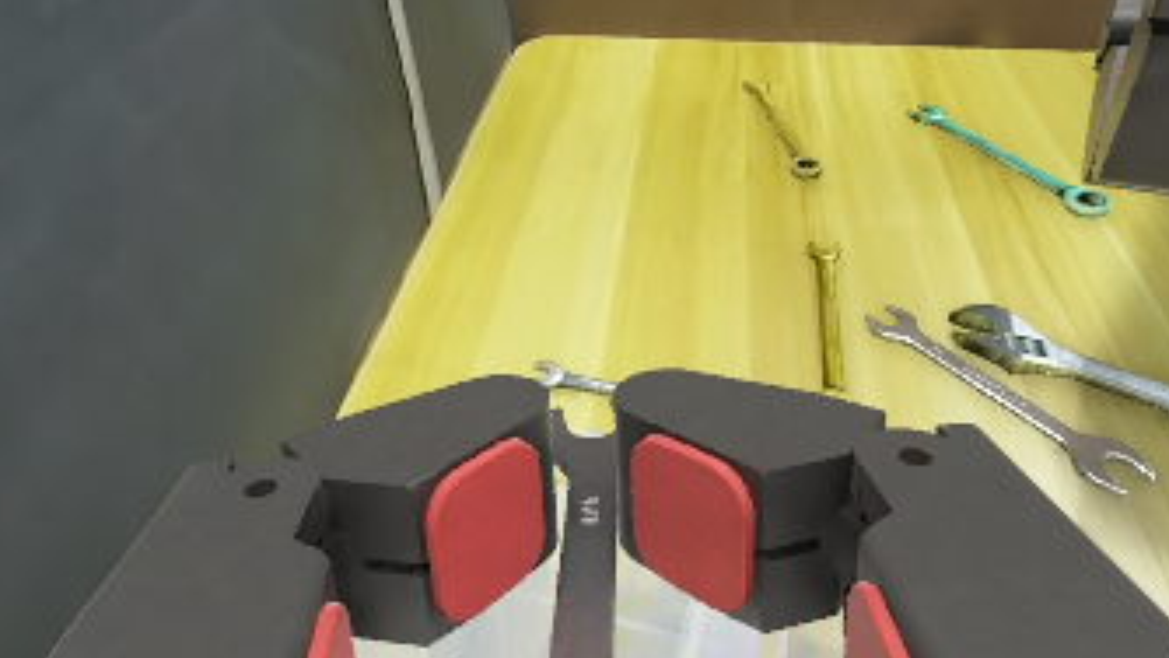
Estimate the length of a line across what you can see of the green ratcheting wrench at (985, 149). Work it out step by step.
True size ≈ 16.6 cm
Edges: (914, 112), (1105, 213)
Apparent size = √((1105 − 914)² + (213 − 112)²) = 216 px
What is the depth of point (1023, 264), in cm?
51.2
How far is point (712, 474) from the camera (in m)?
0.158
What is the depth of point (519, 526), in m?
0.175
